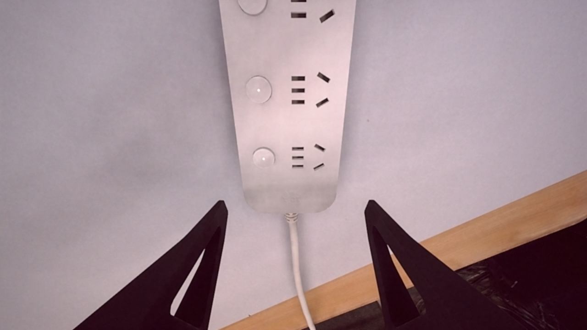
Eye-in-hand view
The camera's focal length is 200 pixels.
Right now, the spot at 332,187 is 3 centimeters from the gripper tips.
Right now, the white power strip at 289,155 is 3 centimeters from the gripper tips.
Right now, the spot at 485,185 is 18 centimeters from the gripper tips.
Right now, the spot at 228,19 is 11 centimeters from the gripper tips.
